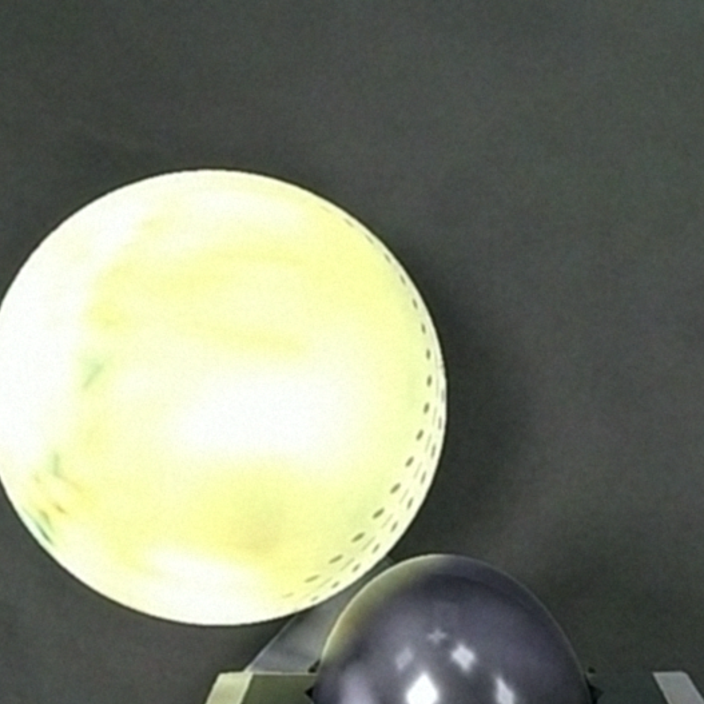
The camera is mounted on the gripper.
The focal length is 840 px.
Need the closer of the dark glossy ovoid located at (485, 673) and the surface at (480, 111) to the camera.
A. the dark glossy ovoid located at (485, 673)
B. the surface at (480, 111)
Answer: A
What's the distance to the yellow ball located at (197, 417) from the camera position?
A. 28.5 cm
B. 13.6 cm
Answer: B
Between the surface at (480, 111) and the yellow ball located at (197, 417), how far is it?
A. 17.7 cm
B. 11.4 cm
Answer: B
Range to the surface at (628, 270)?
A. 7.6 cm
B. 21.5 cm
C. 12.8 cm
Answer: B
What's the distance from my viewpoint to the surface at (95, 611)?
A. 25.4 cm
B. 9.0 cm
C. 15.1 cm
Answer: A
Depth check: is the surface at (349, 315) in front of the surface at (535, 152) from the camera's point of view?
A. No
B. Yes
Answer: B
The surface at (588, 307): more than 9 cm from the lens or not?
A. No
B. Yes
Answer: B
